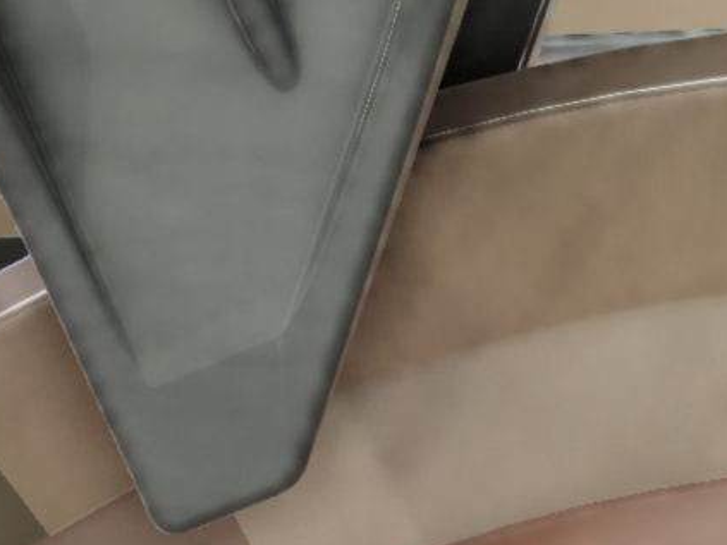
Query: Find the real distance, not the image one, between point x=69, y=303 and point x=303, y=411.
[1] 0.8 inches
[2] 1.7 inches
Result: 1
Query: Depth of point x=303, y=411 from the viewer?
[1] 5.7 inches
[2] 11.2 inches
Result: 2
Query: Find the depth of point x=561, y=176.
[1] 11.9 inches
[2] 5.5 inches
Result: 1
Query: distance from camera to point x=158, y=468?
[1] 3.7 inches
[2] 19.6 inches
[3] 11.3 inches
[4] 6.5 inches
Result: 3
